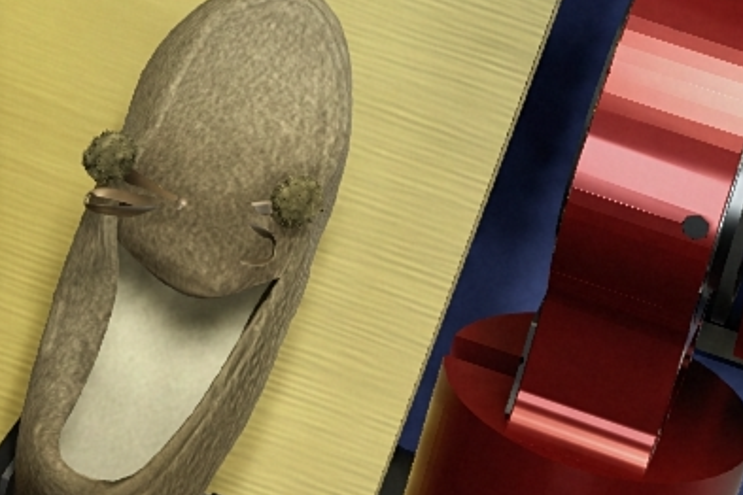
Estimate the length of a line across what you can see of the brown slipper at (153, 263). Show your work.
Physical span ≈ 9.1 cm
Endpoints: (73, 236), (296, 313)
Span in pixels = sqrt((296 - 73)^2 + (313 - 236)^2) = 236 px
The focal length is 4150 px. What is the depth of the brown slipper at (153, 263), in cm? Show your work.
Distance = focal length * physical span / span in pixels = 4150 * 9.1 / 236 = 160.0 cm
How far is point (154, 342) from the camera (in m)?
1.606
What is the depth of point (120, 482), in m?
1.535
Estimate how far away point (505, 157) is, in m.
2.440
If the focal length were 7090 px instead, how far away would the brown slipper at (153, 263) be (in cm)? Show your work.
Distance = focal length * physical span / span in pixels = 7090 * 9.1 / 236 = 273.4 cm
